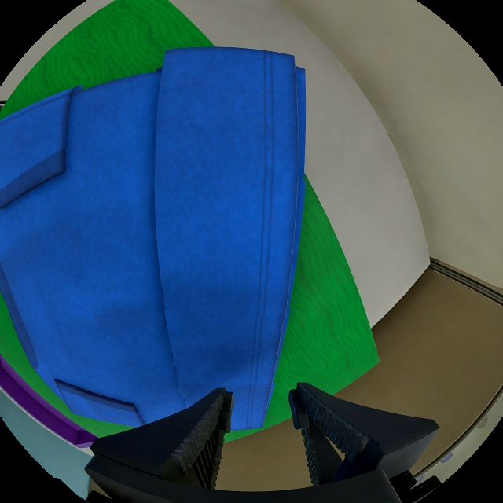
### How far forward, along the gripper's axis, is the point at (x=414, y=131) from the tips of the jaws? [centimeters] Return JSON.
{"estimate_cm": 8}

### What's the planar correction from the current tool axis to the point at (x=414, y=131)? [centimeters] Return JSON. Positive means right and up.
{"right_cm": 21, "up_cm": 23}

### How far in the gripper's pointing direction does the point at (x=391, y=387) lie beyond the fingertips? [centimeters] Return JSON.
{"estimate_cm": 12}

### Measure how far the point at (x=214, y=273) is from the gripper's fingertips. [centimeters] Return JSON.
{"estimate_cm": 7}

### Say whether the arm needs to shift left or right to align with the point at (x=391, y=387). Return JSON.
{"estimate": "right"}

